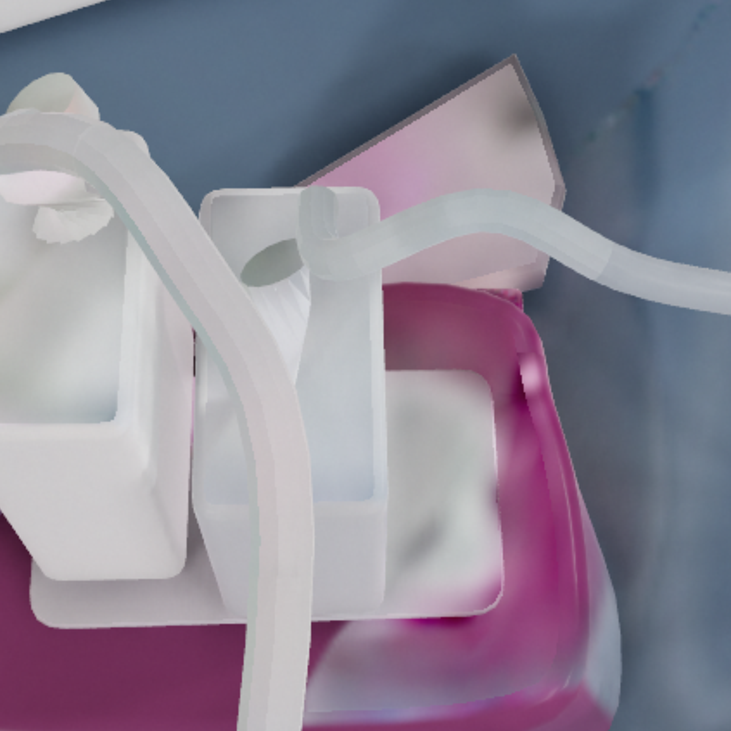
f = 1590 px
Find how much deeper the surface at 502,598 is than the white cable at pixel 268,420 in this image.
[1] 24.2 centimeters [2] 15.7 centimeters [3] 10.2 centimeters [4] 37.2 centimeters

3

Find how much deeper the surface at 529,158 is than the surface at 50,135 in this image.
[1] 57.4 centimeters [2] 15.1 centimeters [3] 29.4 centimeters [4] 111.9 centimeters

2

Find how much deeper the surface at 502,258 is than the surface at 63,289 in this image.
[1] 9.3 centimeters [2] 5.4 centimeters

1

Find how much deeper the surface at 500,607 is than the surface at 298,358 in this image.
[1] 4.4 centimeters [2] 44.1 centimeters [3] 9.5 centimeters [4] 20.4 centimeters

1

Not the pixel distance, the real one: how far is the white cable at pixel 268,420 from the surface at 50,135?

2.8 centimeters

